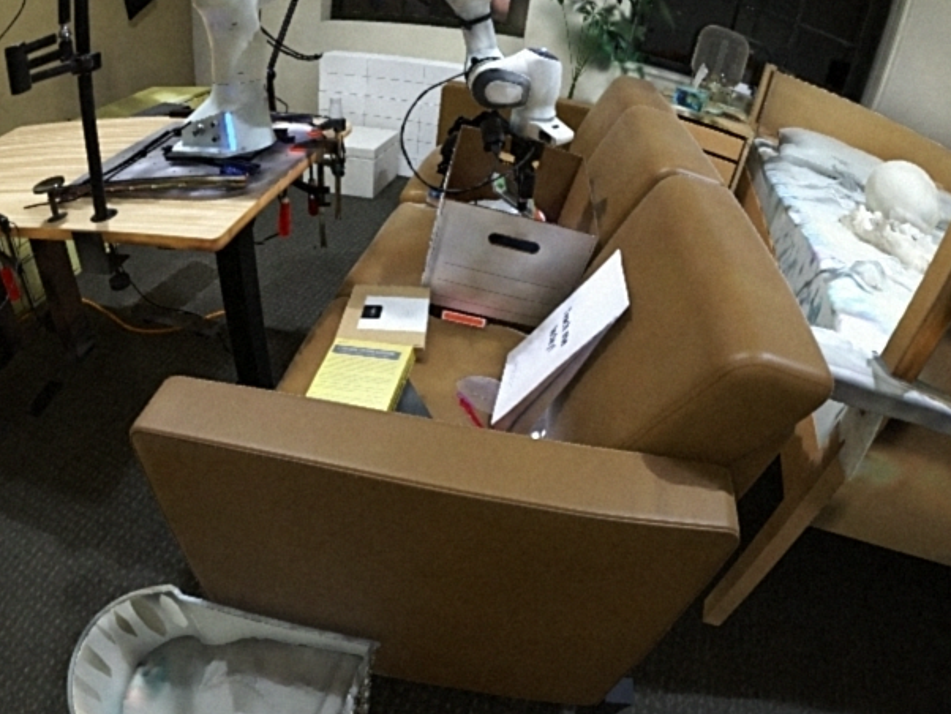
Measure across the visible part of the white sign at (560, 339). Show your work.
True size ~ 32.8 cm
Edge pixels: (492, 424), (620, 266)
Apparent size = sqrt((620 - 492)**2 + (424 - 266)**2) = 203 px
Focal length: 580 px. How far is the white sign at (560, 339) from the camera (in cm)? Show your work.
Distance from the camera = focal length * true size / apparent size = 580 * 32.8 / 203 = 93.7 cm
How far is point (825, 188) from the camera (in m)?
1.785
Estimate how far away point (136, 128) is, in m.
1.169
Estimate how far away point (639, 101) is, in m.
1.410
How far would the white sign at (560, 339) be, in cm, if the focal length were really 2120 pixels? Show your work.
Distance from the camera = focal length * true size / apparent size = 2120 * 32.8 / 203 = 342.5 cm
